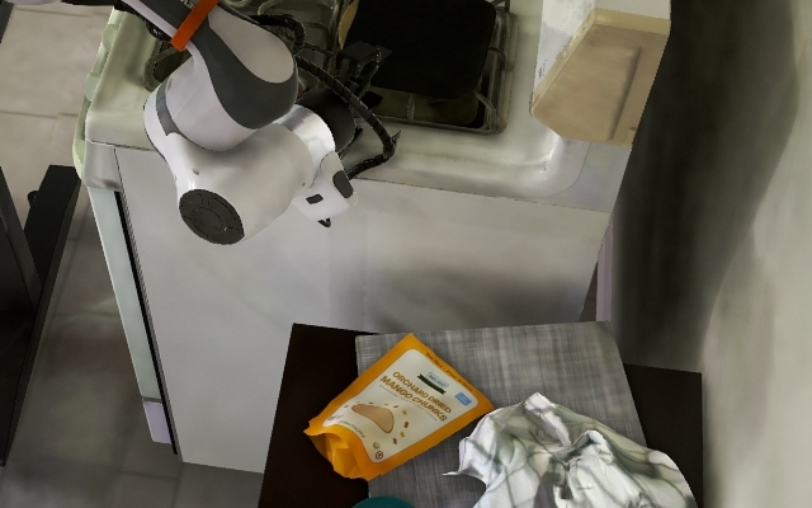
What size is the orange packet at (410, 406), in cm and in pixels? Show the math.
True size ≈ 19.1 cm
Edges: (335, 471), (453, 369)
Apparent size = √((453 − 335)² + (471 − 369)²) = 156 px
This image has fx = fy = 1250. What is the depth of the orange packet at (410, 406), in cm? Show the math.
Depth = focal length × true size ÷ apparent size = 1250 × 19.1 ÷ 156 = 153.0 cm
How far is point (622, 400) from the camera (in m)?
1.494
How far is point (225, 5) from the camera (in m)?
1.188
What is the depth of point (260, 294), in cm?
173.3
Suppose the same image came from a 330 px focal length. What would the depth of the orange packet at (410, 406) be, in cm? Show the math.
Depth = focal length × true size ÷ apparent size = 330 × 19.1 ÷ 156 = 40.4 cm
